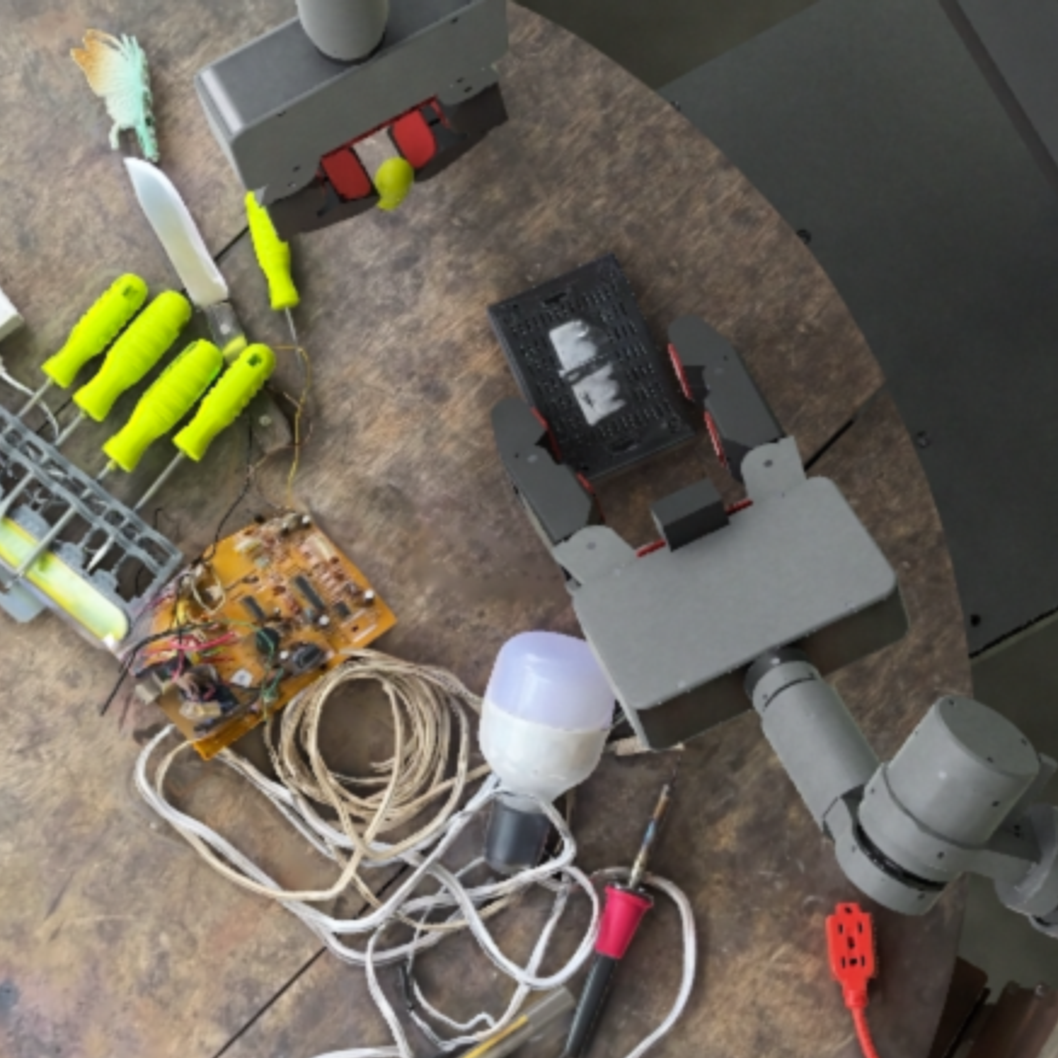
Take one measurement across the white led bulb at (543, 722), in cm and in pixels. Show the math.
True span ~ 10.5 cm
Edge pixels: (521, 791), (572, 636)
Span in the image = sqrt((572 - 521)**2 + (791 - 636)**2) = 163 px
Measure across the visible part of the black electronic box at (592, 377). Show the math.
True span ~ 13.9 cm
Edge pixels: (547, 280), (634, 466)
Span in the image = sqrt((634 - 547)**2 + (466 - 280)**2) = 205 px
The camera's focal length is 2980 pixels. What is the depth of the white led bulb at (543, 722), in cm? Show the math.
Distance = focal length * true span / span in the image = 2980 * 10.5 / 163 = 192.0 cm
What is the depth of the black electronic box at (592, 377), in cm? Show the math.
Distance = focal length * true span / span in the image = 2980 * 13.9 / 205 = 202.1 cm
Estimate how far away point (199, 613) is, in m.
1.976
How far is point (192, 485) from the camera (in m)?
2.009
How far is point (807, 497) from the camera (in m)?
1.810
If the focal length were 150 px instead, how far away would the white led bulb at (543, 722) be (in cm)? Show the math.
Distance = focal length * true span / span in the image = 150 * 10.5 / 163 = 9.7 cm
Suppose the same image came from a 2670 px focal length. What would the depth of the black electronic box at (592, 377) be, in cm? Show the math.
Distance = focal length * true span / span in the image = 2670 * 13.9 / 205 = 181.0 cm
